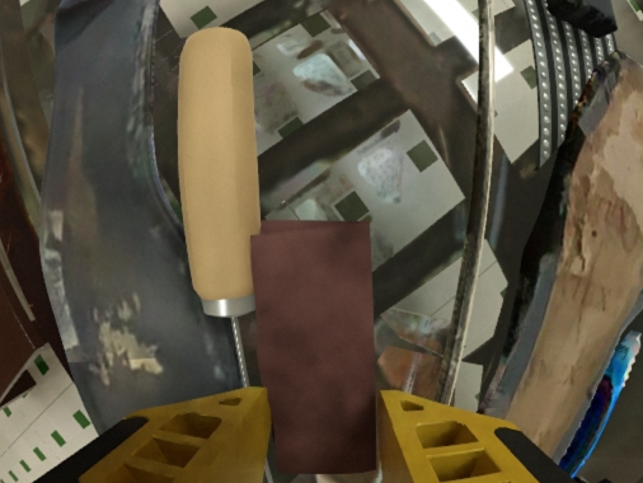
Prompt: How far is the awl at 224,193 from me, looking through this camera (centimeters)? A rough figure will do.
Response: It's 8 centimeters away.

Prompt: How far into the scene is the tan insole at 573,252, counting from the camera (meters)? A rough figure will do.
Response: Maybe 0.10 meters.

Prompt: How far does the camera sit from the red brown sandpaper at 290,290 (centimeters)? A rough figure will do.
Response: Maybe 9 centimeters.

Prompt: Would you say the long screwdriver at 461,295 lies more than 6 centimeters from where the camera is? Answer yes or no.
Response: Yes.

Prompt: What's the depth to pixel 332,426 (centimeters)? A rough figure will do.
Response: I'd say 8 centimeters.

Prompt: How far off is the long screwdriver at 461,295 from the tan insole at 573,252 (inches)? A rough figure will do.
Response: 2 inches

